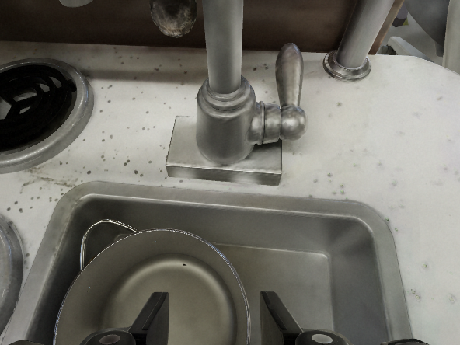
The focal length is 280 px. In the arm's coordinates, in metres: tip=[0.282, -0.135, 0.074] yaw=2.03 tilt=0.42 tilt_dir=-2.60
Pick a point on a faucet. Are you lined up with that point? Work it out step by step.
Faucet: at (227, 47)
Going straight down, the gripper lands at: (220, 325)
Offset right in the picture ≈ 0.008 m
Offset up in the picture ≈ 0.122 m
Picture right, in the arm's axes = (cos(yaw), sin(yaw)) = (cos(2.03), sin(2.03)) = (-0.443, 0.896)
Picture up, in the arm's axes = (-sin(yaw), cos(yaw)) = (-0.896, -0.443)
Move = offset right * picture right + offset up * picture up = 0.008 * (-0.443, 0.896) + 0.122 * (-0.896, -0.443) = (-0.113, -0.047) m
Goal = tip + move = (0.282, -0.135) + (-0.113, -0.047) = (0.169, -0.182) m
Length of the move = sqrt((-0.113)^2 + (-0.047)^2) = 0.122 m
Lined up (within 0.02 m)? 0.122 >= 0.02, so no
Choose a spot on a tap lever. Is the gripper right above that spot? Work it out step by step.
Tap lever: at (290, 81)
Going straight down, the gripper lands at: (220, 325)
Offset right in the picture ≈ 0.053 m
Offset up in the picture ≈ 0.153 m
Picture right, in the arm's axes = (cos(yaw), sin(yaw)) = (cos(2.03), sin(2.03)) = (-0.443, 0.896)
Picture up, in the arm's axes = (-sin(yaw), cos(yaw)) = (-0.896, -0.443)
Move = offset right * picture right + offset up * picture up = 0.053 * (-0.443, 0.896) + 0.153 * (-0.896, -0.443) = (-0.161, -0.020) m
Goal = tip + move = (0.282, -0.135) + (-0.161, -0.020) = (0.121, -0.155) m
Length of the move = sqrt((-0.161)^2 + (-0.020)^2) = 0.162 m
Lined up (within 0.02 m)? 0.162 >= 0.02, so no
